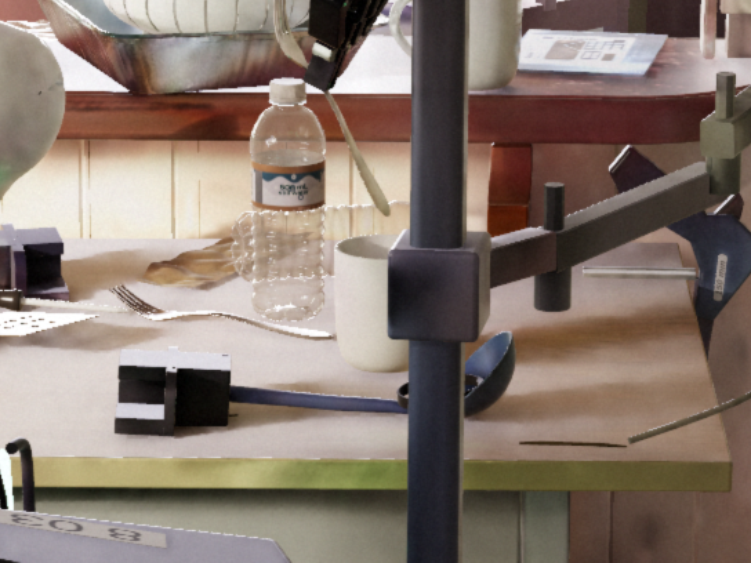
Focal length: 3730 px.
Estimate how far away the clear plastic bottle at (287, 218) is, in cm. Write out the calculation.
True size ≈ 18.2 cm
Edges: (287, 102), (287, 321)
Size in the image = 321 - 102 = 219 px
Depth = focal length × true size / size in the image = 3730 × 18.2 / 219 = 310.0 cm
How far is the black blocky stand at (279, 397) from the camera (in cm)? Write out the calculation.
True size ≈ 21.2 cm
Edges: (119, 389), (398, 403)
Size in the image = √((398 - 119)² + (403 - 389)²) = 279 px
Depth = focal length × true size / size in the image = 3730 × 21.2 / 279 = 283.4 cm
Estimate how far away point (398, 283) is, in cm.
207.9
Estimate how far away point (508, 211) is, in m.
3.349
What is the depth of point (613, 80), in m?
3.272
